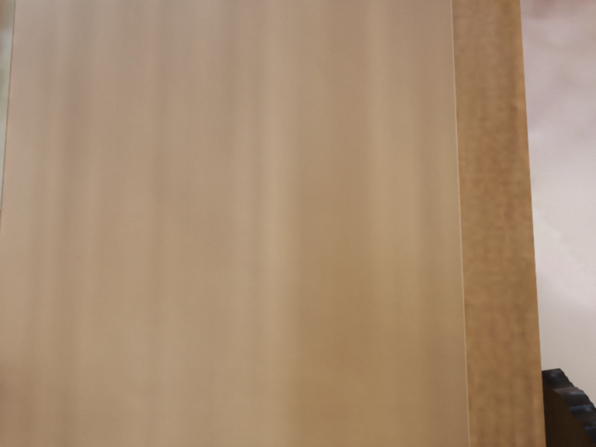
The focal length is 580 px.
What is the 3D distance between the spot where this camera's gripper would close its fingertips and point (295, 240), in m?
0.029

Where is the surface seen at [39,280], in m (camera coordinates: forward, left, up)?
(0.089, 0.040, -0.009)

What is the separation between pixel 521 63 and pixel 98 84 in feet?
0.209

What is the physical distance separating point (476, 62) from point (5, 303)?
79 millimetres

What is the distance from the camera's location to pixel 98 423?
0.276 feet

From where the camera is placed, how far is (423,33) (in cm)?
8.3

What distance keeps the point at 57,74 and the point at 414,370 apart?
7.2cm

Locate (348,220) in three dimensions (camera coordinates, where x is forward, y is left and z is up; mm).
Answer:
(82, -7, 0)

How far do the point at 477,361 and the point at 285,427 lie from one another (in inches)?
1.08

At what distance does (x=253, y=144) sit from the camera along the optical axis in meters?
0.086

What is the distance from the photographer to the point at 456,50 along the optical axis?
0.269 feet

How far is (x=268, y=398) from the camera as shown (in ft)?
0.263

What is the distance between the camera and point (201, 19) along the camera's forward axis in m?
0.090

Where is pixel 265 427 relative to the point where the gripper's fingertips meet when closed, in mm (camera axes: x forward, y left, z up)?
(-22, -1, -4)

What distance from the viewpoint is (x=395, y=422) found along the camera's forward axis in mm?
77

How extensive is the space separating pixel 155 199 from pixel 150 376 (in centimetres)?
2.6

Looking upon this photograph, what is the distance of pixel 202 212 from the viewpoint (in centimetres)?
8.6

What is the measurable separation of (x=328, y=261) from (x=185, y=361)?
25 mm

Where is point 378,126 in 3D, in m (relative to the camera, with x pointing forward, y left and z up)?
(0.083, -0.011, 0.014)

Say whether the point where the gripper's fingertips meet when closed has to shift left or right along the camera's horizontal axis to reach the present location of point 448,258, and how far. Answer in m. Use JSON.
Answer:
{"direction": "right", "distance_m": 0.026}

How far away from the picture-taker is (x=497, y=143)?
0.079 meters
